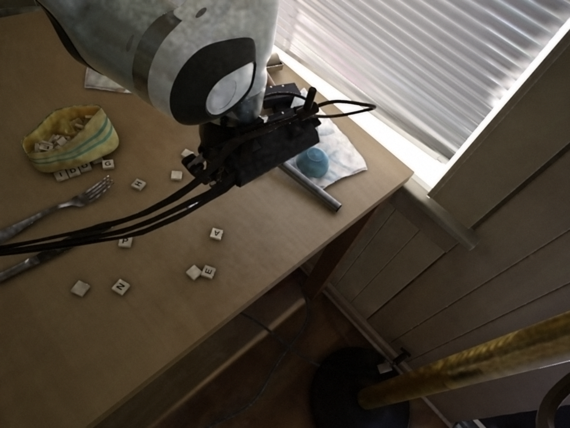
How far into the scene is the table knife at x=21, y=265, counting from the camera? [centimeters]

55.3

Between pixel x=167, y=391 and the table knife at x=21, y=265, what's the distance? [centimeters]

77.9

How far into the scene is pixel x=167, y=391, counting from the camera? [centimeters]

116.2

For my depth test, please say which of the fork at x=14, y=229 and pixel x=516, y=256 is the farther object.

pixel x=516, y=256

